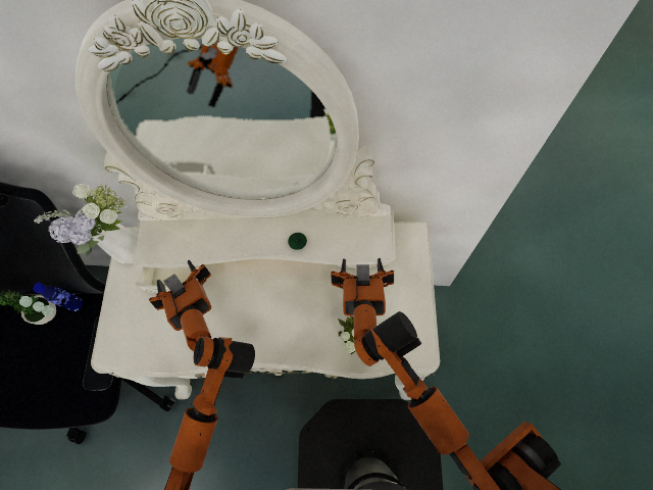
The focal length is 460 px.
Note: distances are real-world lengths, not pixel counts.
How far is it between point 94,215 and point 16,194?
330 mm

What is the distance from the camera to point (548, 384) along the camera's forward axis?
1.933 m

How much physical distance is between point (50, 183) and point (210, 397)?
104.5 cm

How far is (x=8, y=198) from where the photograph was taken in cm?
126.4

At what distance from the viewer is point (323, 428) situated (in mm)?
1547

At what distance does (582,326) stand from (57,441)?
2333 millimetres

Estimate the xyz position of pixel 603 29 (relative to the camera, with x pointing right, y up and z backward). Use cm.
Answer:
(45.9, 35.8, -75.8)

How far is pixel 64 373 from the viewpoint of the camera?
1.627m

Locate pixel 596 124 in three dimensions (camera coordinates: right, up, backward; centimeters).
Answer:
(141.4, 63.3, -239.4)

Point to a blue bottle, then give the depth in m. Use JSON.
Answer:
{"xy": [73, 302], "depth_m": 1.669}

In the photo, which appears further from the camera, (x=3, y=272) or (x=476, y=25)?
(x=3, y=272)

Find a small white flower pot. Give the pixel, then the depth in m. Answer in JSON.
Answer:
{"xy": [40, 309], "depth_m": 1.608}

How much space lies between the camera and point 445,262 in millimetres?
1837

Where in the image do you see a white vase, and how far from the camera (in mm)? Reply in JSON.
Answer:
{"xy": [98, 223], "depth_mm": 1150}

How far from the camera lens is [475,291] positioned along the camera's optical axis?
210.0 cm

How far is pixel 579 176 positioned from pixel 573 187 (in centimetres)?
7.3

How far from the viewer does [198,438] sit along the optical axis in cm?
79.0

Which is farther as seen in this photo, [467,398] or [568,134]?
[568,134]

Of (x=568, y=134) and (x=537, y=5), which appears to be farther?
(x=568, y=134)

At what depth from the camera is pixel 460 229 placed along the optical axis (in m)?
1.529
